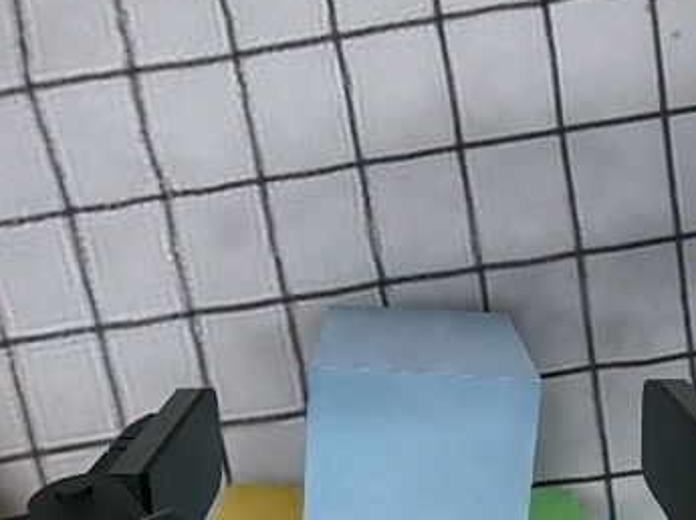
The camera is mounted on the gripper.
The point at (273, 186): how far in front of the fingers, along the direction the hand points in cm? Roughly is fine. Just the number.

13

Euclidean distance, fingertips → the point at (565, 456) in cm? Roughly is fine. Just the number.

17

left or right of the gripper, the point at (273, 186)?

left

